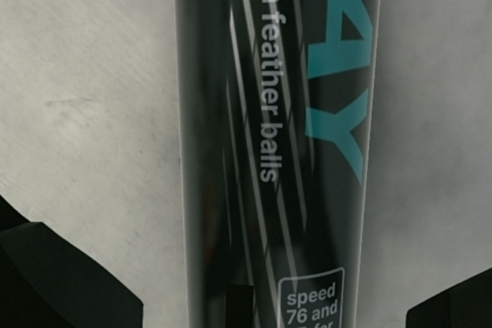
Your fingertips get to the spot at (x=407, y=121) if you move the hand 6.4 centimetres to the right, 6.2 centimetres up and 5.5 centimetres forward.
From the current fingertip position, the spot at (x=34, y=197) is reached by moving 11.7 centimetres to the left, 2.5 centimetres up and 6.0 centimetres forward.
